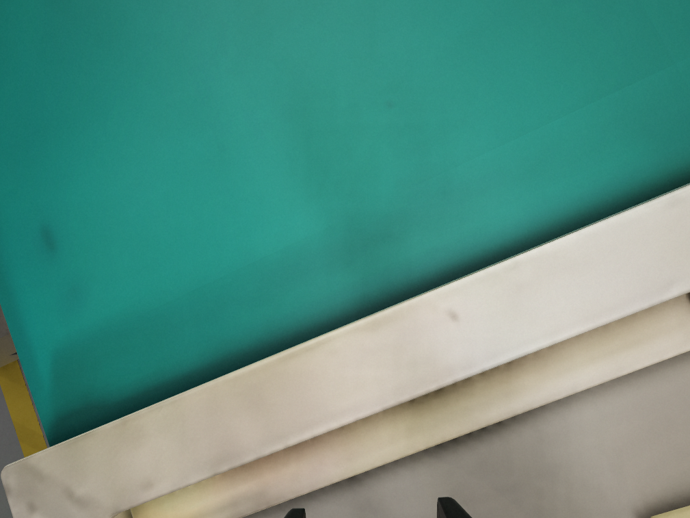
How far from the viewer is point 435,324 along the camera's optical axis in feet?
0.47

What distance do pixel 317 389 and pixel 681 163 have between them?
133mm

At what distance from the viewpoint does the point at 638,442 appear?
149 millimetres

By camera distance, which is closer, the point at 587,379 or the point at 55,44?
the point at 587,379

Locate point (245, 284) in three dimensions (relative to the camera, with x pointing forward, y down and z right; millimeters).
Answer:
(177, 9, -35)

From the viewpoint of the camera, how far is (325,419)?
147 mm

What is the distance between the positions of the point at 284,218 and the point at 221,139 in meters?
0.04

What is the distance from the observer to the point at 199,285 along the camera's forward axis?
18.0 centimetres

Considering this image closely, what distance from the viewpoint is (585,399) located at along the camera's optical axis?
0.15m

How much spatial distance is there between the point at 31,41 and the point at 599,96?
211mm

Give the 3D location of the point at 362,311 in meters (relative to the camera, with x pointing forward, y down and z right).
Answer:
(0.170, 0.018, 0.006)

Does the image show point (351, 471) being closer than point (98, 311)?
Yes

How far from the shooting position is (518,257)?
142 mm

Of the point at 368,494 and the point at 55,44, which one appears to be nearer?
the point at 368,494

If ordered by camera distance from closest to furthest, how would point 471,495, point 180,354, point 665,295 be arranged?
point 665,295
point 471,495
point 180,354

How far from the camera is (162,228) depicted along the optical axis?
7.21 inches

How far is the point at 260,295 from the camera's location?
6.91 inches

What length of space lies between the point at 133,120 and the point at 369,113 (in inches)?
3.51

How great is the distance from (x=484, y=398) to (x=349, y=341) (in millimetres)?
45

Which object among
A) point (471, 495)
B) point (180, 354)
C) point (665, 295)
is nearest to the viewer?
point (665, 295)

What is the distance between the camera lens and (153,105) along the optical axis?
187mm

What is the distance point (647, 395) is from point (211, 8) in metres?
0.20

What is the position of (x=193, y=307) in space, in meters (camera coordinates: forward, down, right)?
(0.179, 0.017, -0.054)
